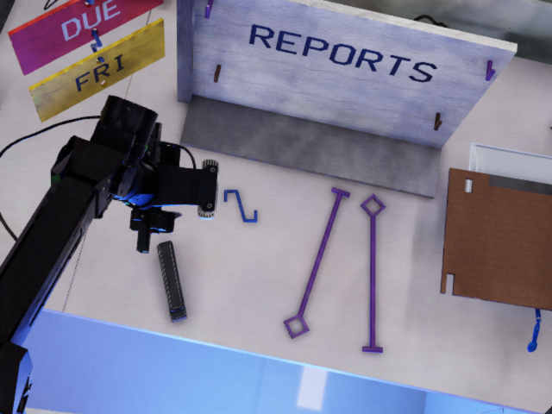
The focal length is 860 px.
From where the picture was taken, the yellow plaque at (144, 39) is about 3.7 feet away.
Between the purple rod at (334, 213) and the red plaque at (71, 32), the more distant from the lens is the purple rod.
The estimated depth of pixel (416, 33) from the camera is 3.5 feet.
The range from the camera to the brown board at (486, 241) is 4.0 feet.
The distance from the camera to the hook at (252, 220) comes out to 4.3 feet.
